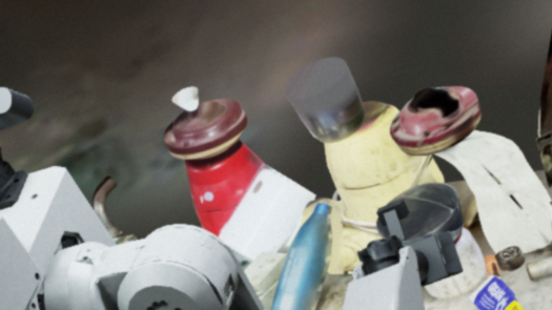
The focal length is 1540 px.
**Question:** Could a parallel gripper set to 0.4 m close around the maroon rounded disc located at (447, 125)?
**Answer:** Yep

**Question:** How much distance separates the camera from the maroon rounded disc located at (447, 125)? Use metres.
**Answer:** 2.65 m

